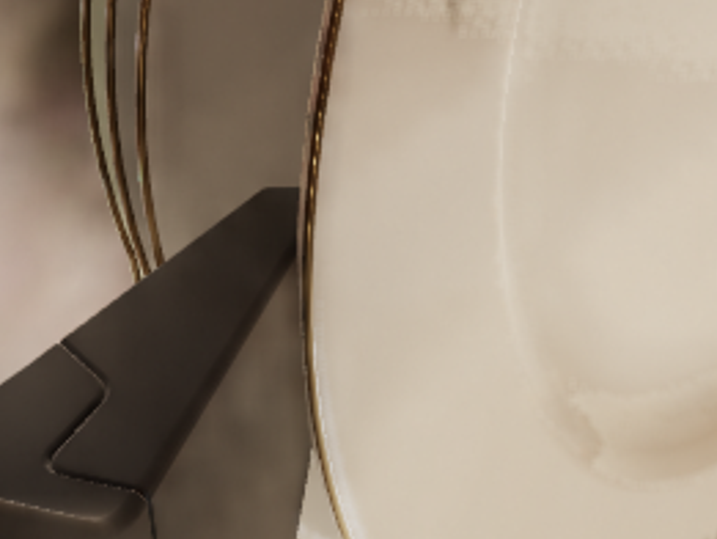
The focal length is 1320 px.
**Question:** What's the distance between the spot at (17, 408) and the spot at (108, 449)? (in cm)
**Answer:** approx 0.7 cm

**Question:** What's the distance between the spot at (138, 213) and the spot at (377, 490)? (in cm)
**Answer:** approx 4.0 cm

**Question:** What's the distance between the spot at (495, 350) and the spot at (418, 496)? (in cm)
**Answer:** approx 1.7 cm

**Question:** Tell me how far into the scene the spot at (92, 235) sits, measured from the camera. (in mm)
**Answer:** Around 168 mm.

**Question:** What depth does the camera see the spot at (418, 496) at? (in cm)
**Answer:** 11.7 cm or so.

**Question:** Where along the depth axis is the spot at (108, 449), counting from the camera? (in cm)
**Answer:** 6.4 cm, roughly.

